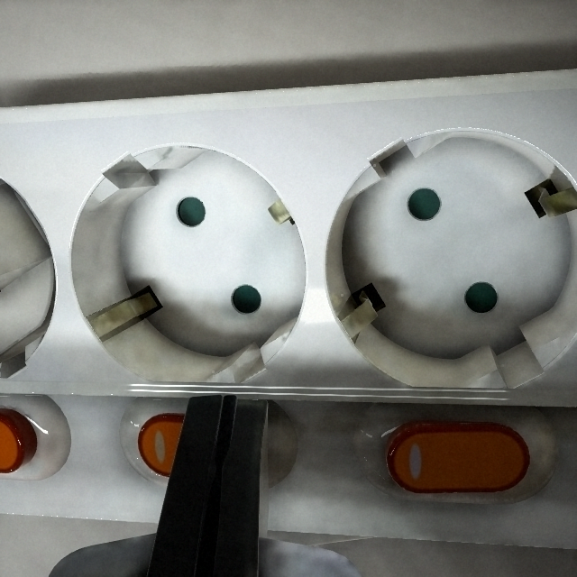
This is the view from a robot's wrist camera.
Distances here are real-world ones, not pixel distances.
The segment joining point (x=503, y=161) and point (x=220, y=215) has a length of 5.0 centimetres.
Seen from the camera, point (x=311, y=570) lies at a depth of 7.7 centimetres.
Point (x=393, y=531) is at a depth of 11.7 centimetres.
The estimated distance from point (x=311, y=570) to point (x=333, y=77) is 9.8 centimetres.
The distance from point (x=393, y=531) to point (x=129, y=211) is 7.4 centimetres.
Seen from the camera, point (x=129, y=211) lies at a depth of 13.0 centimetres.
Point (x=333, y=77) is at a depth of 14.1 centimetres.
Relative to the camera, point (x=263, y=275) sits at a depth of 12.7 centimetres.
